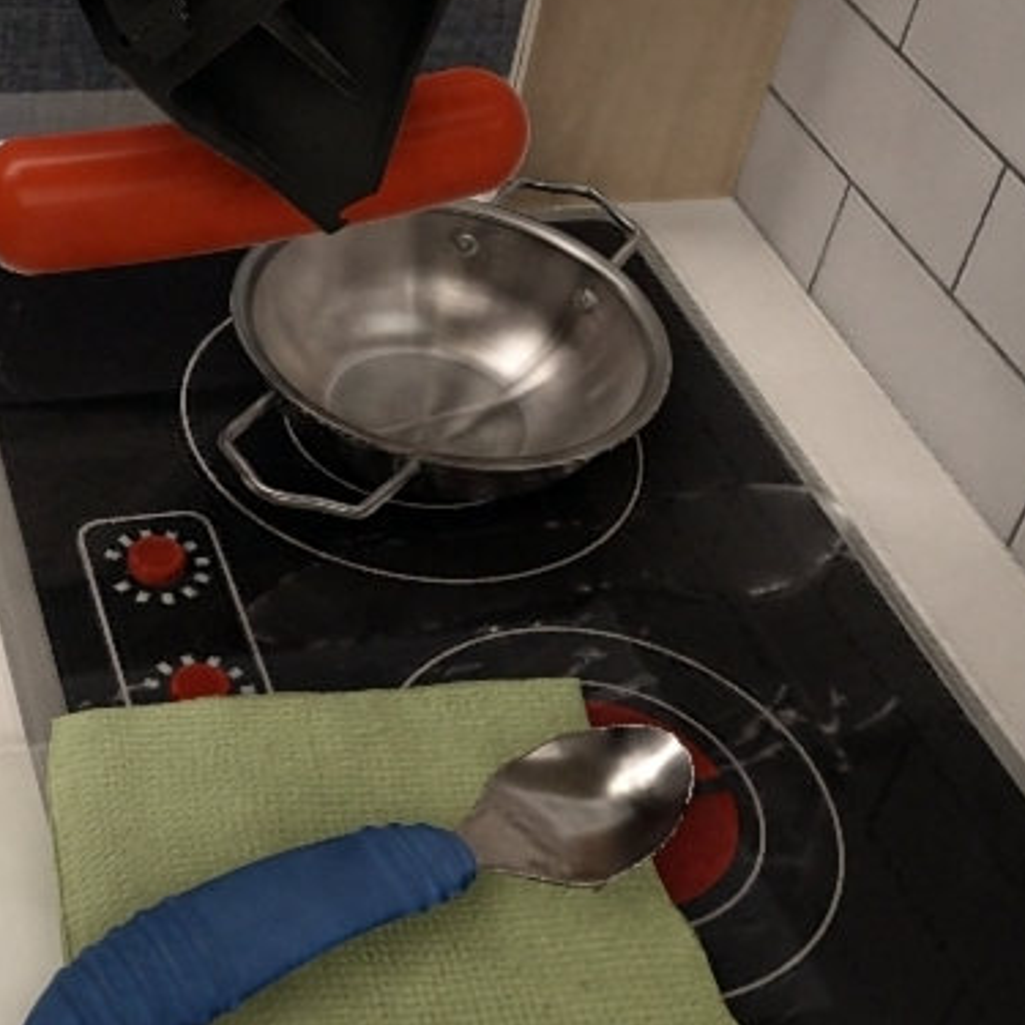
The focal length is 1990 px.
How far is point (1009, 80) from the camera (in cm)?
44.8
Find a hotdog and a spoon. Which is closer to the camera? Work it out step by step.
Hotdog: pixel (146, 200), depth ≈ 37.6 cm
Spoon: pixel (211, 958), depth ≈ 31.9 cm
Depths: 31.9 < 37.6
Closer: spoon
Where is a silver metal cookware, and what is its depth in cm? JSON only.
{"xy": [433, 386], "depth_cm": 47.0}
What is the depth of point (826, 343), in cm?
51.6
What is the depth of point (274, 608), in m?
0.408
